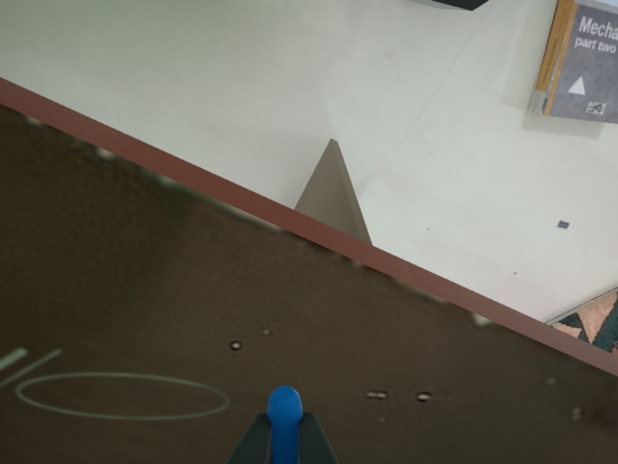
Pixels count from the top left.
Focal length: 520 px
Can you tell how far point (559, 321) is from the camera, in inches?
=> 55.7
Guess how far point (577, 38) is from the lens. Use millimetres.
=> 1087
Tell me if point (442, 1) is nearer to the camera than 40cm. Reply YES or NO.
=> NO.
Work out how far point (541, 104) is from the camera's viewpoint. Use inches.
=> 45.5
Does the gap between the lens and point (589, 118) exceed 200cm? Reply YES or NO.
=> NO.
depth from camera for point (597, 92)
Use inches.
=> 44.7
